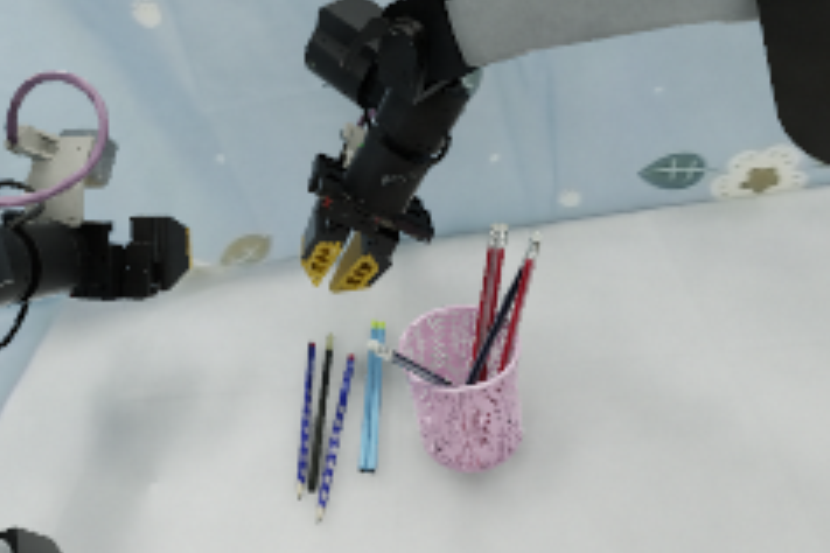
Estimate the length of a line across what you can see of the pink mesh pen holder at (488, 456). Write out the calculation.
Actual size ~ 12.4 cm
Edge pixels: (460, 305), (460, 472)
Apparent size = 472 - 305 = 167 px
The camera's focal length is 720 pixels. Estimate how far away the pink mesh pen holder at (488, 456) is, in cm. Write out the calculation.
Depth = focal length * actual size / apparent size = 720 * 12.4 / 167 = 53.5 cm
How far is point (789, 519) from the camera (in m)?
0.469
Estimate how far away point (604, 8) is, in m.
0.375
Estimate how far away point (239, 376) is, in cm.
67.5
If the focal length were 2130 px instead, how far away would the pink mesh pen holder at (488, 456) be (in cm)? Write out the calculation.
Depth = focal length * actual size / apparent size = 2130 * 12.4 / 167 = 158.2 cm
